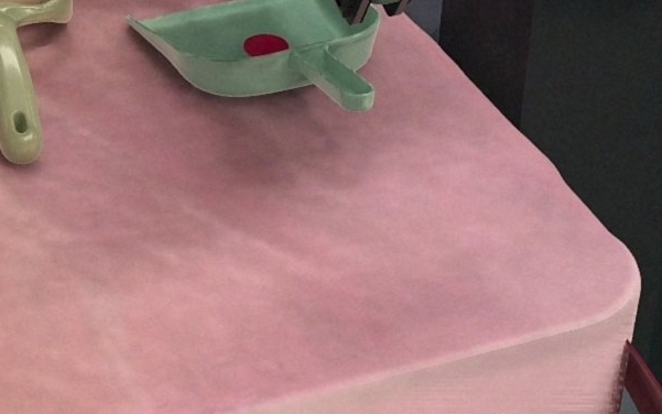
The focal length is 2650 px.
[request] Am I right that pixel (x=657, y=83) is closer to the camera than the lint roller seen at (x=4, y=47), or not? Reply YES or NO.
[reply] NO
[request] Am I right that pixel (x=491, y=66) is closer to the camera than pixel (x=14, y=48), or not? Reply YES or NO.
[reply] NO
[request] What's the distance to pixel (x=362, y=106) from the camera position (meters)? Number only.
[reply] 1.59
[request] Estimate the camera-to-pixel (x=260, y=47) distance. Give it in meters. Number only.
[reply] 1.70
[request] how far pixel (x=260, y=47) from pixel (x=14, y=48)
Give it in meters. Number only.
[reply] 0.17
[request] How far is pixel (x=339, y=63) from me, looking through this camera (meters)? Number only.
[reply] 1.63
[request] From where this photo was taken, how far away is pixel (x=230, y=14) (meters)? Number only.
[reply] 1.74
